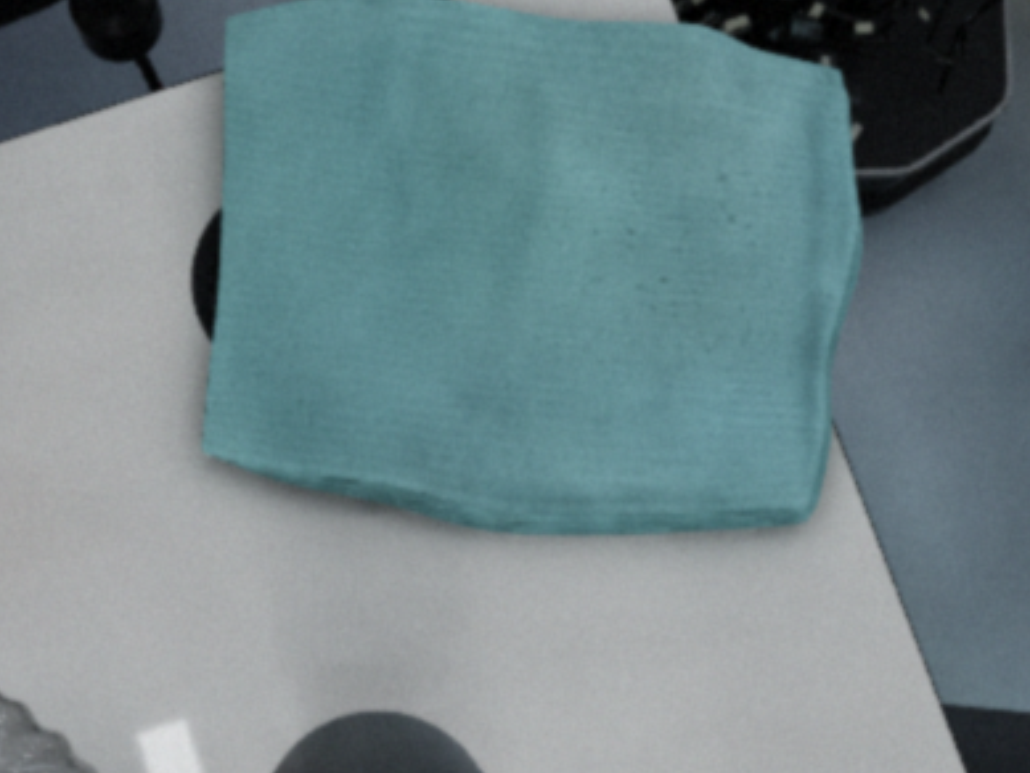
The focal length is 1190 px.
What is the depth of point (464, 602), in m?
0.481
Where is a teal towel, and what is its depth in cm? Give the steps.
Location: (438, 162)
Opposite edges: (220, 237), (849, 306)
Size in pixels = sqrt((849 - 220)^2 + (306 - 237)^2) = 633 px
Real size: about 25.1 cm
Depth = focal length * real size / size in pixels = 1190 * 25.1 / 633 = 47.2 cm
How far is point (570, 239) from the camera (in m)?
0.479
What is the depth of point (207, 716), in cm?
47.8
